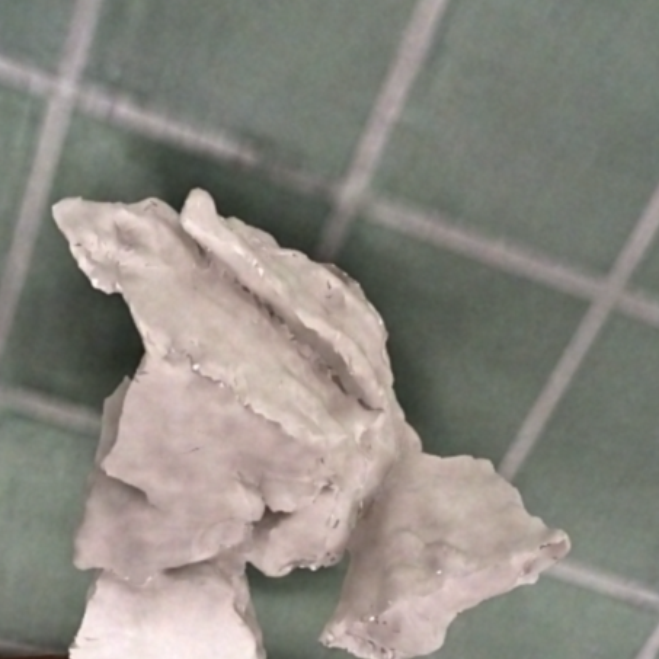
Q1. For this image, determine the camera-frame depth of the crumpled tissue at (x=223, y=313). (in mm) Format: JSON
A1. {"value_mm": 127}

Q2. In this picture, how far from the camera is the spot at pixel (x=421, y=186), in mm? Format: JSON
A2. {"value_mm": 143}

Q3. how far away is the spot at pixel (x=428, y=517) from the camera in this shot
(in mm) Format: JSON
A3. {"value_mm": 137}

